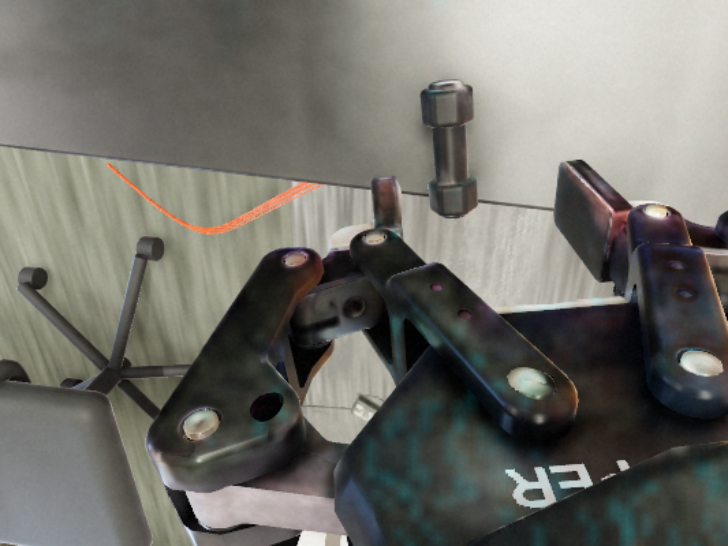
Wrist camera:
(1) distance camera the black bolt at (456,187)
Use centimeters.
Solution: 21 centimeters
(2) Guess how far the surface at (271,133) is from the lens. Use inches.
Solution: 9 inches
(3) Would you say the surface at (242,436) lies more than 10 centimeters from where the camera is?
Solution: no
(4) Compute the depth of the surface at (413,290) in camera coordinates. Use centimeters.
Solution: 10 centimeters
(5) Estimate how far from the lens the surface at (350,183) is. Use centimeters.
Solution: 24 centimeters
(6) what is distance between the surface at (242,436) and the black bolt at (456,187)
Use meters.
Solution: 0.16 meters
